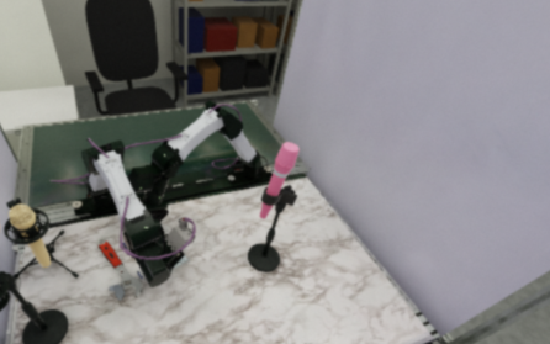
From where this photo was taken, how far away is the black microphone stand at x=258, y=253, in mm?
1020
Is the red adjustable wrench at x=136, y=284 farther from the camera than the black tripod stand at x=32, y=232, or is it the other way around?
red adjustable wrench
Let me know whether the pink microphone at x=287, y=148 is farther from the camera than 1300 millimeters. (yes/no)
No.
